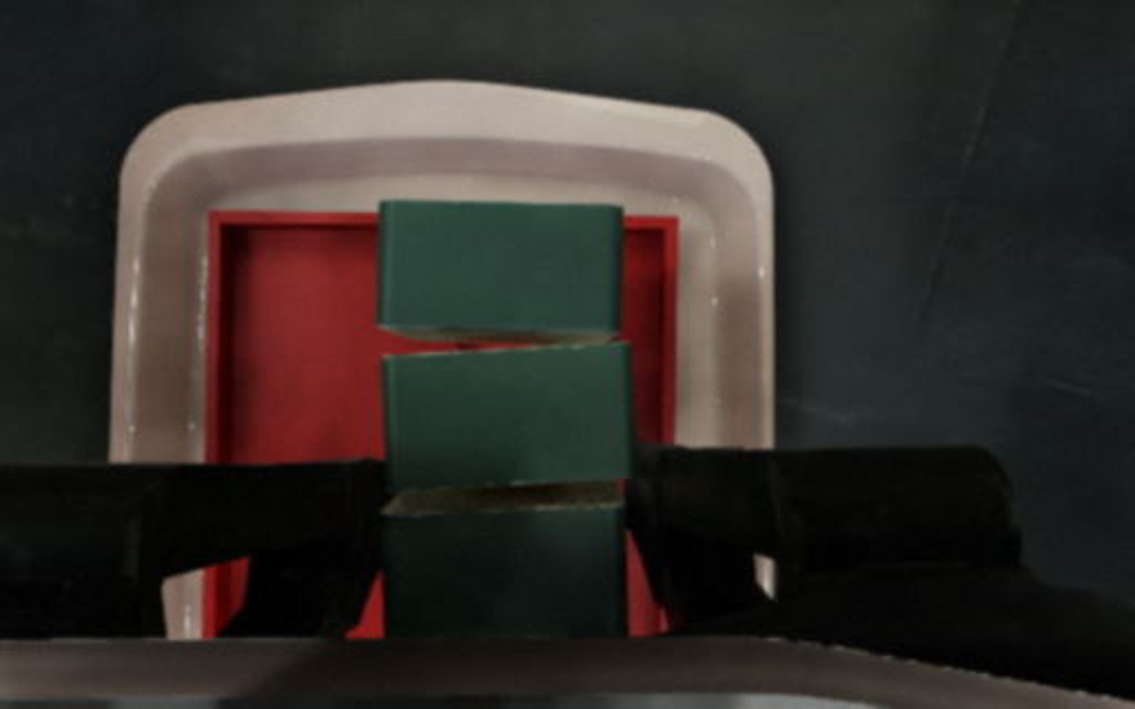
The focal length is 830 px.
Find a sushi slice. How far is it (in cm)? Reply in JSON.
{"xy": [477, 417], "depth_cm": 11.8}
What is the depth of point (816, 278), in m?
0.20
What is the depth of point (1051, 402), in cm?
19.8
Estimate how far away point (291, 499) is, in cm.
9.9
